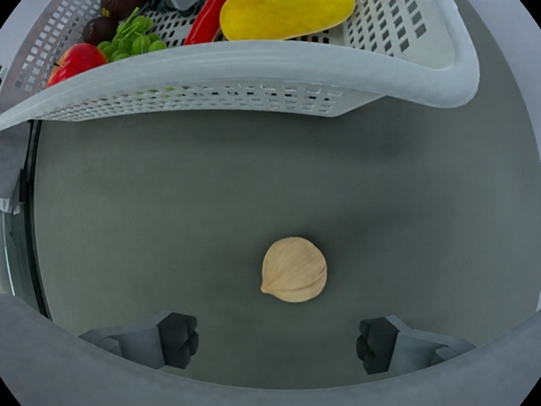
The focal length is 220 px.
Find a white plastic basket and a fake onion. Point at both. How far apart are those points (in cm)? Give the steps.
White plastic basket: at (444, 44), depth ≈ 5.3 cm
Fake onion: at (300, 277), depth ≈ 11.4 cm
Offset across the image ≈ 11.7 cm
Depth offset = 11.4 − 5.3 = 6.1 cm
Distance = √(offset across the image² + depth offset²) = √(11.7² + 6.1²) = 13.2 cm
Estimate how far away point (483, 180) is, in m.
0.145
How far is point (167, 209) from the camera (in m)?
0.163
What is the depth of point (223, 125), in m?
0.163
